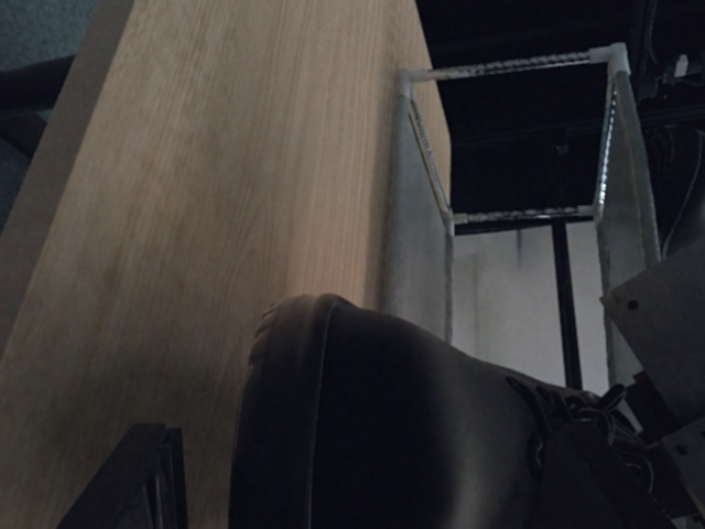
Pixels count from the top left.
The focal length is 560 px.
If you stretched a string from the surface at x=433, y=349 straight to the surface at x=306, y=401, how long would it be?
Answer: ~42 mm
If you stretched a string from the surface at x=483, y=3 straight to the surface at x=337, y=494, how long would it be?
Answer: ~1765 mm
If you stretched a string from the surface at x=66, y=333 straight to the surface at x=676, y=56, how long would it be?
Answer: ~1649 mm
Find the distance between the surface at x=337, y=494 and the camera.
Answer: ~101 mm
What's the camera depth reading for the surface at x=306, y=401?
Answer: ~105 mm
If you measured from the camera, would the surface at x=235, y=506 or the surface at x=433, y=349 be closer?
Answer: the surface at x=235, y=506
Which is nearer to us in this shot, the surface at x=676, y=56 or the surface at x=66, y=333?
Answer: the surface at x=66, y=333
